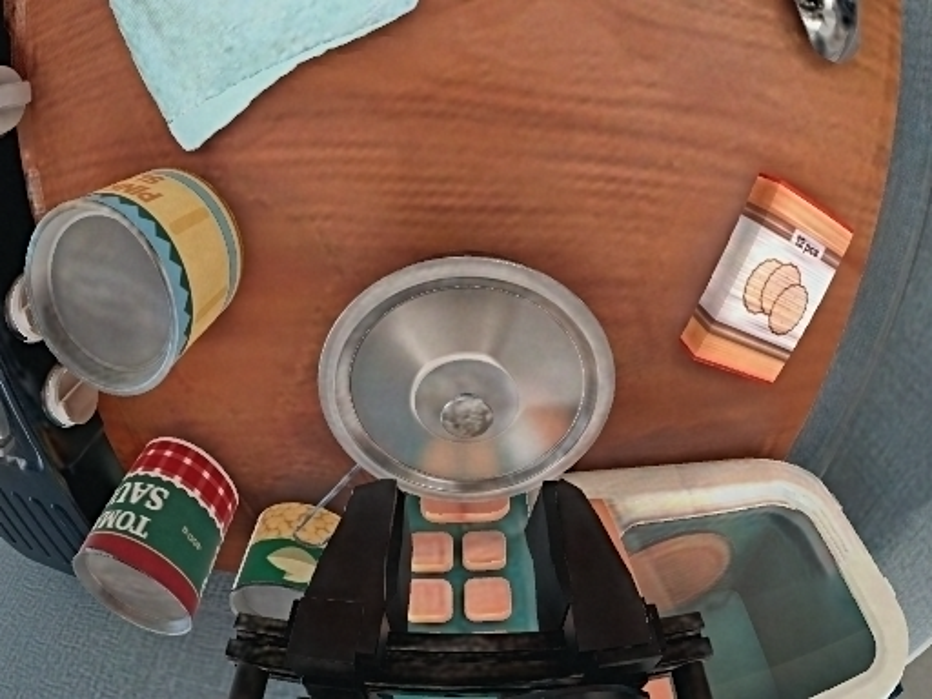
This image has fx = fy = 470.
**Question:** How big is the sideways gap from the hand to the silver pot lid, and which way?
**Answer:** Right 1 millimeter

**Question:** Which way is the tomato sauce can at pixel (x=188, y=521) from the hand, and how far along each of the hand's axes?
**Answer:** Left 128 millimeters, then down 62 millimeters, then forward 35 millimeters

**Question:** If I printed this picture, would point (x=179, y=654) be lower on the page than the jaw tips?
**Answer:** Yes

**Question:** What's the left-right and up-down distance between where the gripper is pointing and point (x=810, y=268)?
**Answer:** Right 132 millimeters, then up 50 millimeters

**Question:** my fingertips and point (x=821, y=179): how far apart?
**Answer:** 182 millimeters

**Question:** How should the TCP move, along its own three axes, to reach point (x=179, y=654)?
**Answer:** Left 186 millimeters, then down 184 millimeters, then forward 11 millimeters

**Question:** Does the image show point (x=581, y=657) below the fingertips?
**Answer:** Yes

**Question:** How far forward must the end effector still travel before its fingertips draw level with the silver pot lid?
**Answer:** 44 millimeters

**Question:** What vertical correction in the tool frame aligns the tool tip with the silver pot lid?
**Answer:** Up 9 millimeters

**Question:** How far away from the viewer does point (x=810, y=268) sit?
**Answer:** 145 millimeters

